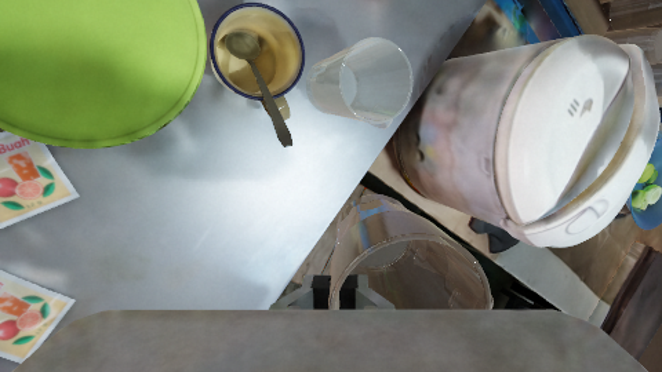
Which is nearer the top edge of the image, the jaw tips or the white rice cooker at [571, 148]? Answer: The white rice cooker at [571, 148].
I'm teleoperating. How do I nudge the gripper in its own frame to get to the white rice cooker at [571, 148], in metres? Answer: 0.245m to the right; 0.050m up; 0.202m forward.
